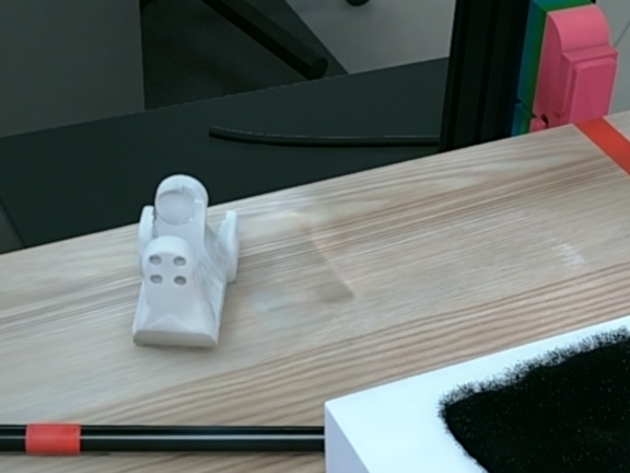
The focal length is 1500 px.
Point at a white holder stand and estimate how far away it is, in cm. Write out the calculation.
Pixel: (174, 266)
Opposite edges: (182, 344), (192, 178)
Apparent size = sqrt((192 - 182)**2 + (344 - 178)**2) = 166 px
Physical size ~ 7.2 cm
Distance = focal length * physical size / apparent size = 1500 * 7.2 / 166 = 65.1 cm
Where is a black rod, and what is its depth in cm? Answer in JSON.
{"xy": [24, 434], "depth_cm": 59.9}
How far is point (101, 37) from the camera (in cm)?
133.6
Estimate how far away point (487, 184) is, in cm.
78.3
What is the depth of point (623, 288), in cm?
72.6
